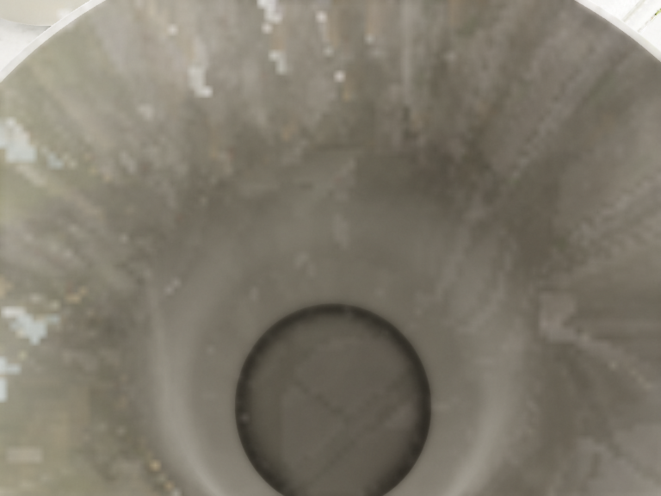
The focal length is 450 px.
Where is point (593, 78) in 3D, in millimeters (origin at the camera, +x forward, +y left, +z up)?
(57, -33, 21)

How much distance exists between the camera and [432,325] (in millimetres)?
162

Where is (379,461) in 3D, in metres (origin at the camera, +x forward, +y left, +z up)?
(0.175, -0.019, -0.082)

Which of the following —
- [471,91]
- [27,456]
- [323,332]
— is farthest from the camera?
[323,332]

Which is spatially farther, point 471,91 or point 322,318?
point 322,318

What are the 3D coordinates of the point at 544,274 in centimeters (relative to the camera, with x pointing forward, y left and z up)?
(7.3, -3.5, -0.4)

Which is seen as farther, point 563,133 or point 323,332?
point 323,332

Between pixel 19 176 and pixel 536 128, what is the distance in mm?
68

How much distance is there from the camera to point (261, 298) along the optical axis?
167 mm

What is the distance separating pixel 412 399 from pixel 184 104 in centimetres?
15.3

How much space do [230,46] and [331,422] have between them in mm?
152

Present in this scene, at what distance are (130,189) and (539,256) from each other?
6.5 cm

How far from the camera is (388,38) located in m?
0.069

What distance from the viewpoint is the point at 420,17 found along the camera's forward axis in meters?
0.065

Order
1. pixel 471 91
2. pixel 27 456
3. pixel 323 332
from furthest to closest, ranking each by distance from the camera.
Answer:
pixel 323 332
pixel 471 91
pixel 27 456

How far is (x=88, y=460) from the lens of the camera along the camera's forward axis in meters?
0.049

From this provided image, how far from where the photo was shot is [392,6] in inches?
2.56

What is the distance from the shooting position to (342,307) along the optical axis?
199 mm

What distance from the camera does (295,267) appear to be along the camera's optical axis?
0.526ft

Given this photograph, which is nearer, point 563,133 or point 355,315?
point 563,133

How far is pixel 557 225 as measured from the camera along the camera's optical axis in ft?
0.224

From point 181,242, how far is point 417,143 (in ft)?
0.159

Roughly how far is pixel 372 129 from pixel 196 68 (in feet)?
0.107
